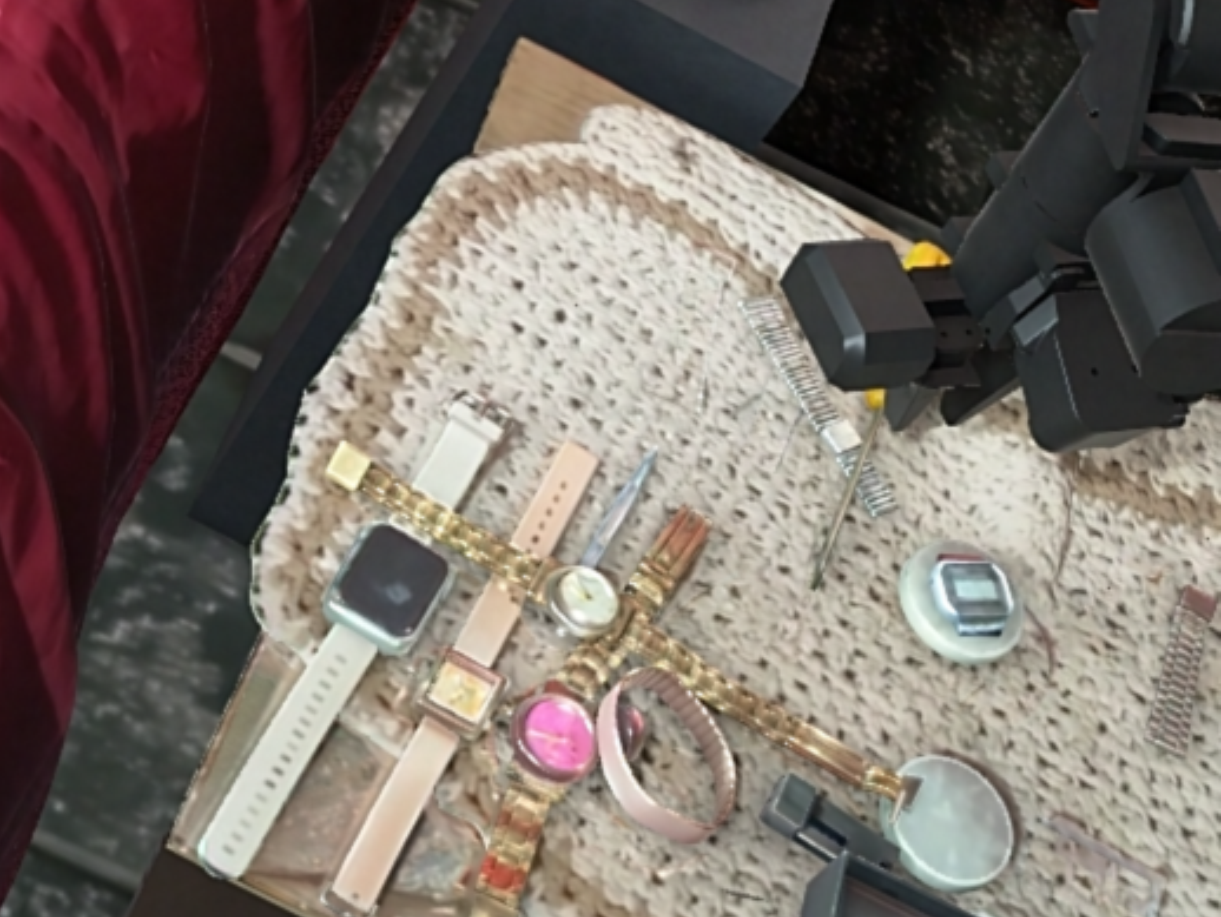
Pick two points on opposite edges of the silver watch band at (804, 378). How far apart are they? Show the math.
Physical span ≈ 8.6 cm
Opposite edges: (754, 297), (855, 460)
Span in the image = √((855 − 754)² + (460 − 297)²) = 192 px
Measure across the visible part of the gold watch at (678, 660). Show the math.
Physical span ≈ 27.2 cm
Opposite edges: (330, 461), (914, 796)
Span in the image = √((914 − 330)² + (796 − 461)²) = 673 px
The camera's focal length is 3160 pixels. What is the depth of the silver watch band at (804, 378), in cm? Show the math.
Distance from the camera = focal length × physical span ÷ span in the image = 3160 × 8.6 ÷ 192 = 141.5 cm
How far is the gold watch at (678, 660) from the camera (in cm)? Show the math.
Distance from the camera = focal length × physical span ÷ span in the image = 3160 × 27.2 ÷ 673 = 127.7 cm
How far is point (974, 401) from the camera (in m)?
1.339
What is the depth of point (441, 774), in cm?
122.5
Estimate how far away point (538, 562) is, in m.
1.288
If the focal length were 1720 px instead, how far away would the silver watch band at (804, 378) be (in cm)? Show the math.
Distance from the camera = focal length × physical span ÷ span in the image = 1720 × 8.6 ÷ 192 = 77.0 cm
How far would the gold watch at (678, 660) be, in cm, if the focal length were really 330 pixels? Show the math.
Distance from the camera = focal length × physical span ÷ span in the image = 330 × 27.2 ÷ 673 = 13.3 cm
